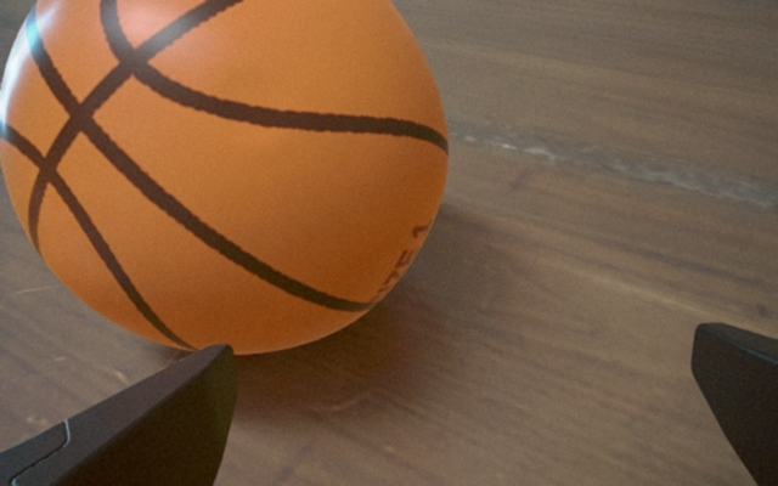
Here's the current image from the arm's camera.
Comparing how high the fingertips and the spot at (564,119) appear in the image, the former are lower.
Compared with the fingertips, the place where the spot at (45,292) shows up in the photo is higher.
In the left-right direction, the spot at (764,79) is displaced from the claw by 7.4 inches right.
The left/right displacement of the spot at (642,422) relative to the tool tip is 2.1 inches right.
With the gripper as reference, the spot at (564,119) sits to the right.
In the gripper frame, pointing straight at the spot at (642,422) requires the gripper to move down.
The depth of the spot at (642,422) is 6.2 inches.
